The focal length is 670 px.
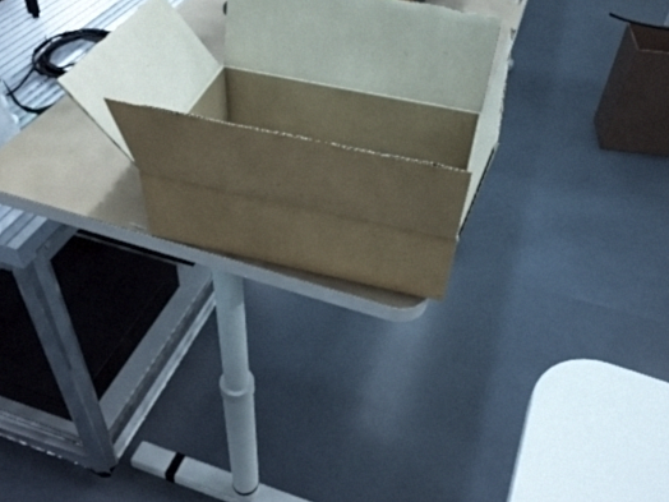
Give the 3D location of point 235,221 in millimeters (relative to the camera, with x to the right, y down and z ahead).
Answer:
(-110, -33, 749)

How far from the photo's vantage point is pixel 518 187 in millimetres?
2349

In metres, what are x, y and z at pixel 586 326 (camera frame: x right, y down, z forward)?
(0.718, 0.213, 1.916)

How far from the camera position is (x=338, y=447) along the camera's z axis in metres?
1.62

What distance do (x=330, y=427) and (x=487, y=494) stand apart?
0.39 meters

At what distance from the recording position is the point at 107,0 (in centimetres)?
150.8

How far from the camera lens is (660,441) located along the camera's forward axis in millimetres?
692

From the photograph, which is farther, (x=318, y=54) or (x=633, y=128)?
(x=633, y=128)

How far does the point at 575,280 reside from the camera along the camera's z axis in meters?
2.04

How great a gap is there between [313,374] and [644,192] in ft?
4.60

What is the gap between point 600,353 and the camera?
1.85m

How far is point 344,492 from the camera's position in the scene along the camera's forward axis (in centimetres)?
153.9

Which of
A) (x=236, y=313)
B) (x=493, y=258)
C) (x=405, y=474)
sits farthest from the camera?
(x=493, y=258)

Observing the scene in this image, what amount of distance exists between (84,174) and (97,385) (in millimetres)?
731

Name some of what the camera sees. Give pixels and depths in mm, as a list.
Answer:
- cardboard box (368, 136): 913 mm

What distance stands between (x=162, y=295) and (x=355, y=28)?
1.01m

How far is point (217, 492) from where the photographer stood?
148.4 centimetres

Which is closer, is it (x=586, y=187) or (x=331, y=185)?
(x=331, y=185)
